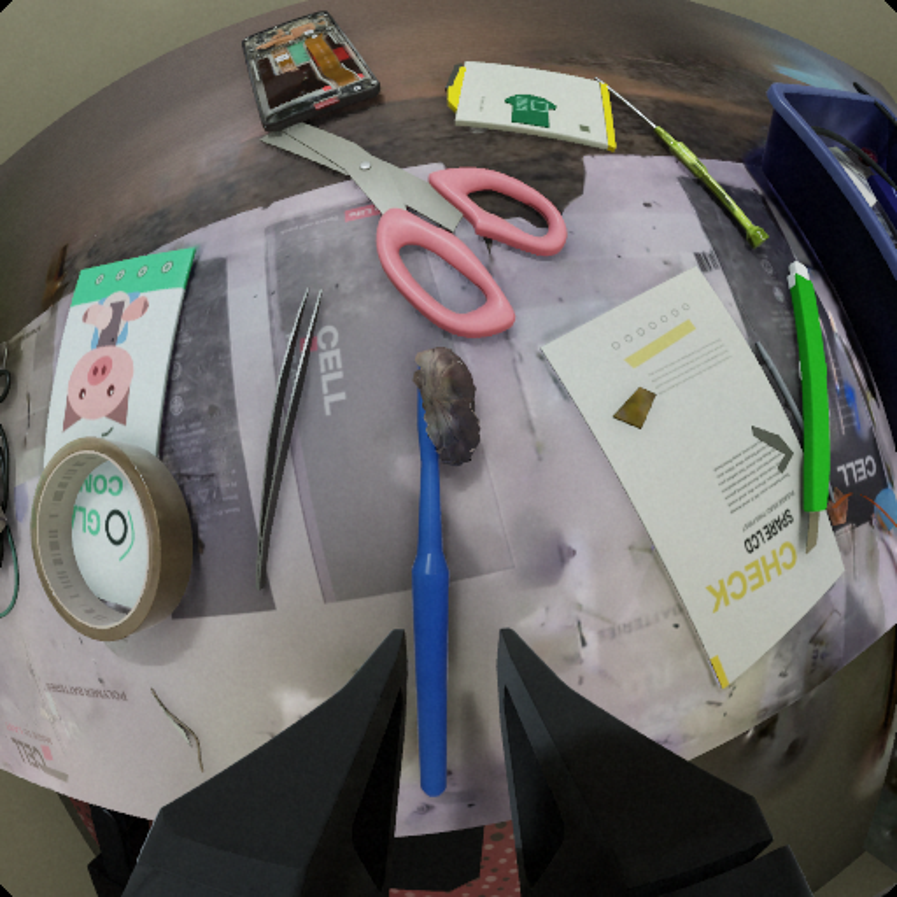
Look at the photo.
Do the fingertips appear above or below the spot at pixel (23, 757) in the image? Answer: Above.
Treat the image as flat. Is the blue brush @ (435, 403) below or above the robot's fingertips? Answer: Above.
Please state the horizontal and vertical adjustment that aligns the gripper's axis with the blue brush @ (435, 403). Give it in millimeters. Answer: Left by 5 mm, then up by 46 mm.
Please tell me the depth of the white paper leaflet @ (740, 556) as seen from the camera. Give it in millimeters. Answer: 170 mm.
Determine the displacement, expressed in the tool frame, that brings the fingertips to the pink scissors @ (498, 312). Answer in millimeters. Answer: Right by 21 mm, then up by 80 mm, then forward by 103 mm.
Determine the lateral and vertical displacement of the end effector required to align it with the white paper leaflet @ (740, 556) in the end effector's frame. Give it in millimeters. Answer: Right by 140 mm, then down by 22 mm.
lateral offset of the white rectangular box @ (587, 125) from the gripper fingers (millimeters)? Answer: Right by 82 mm.
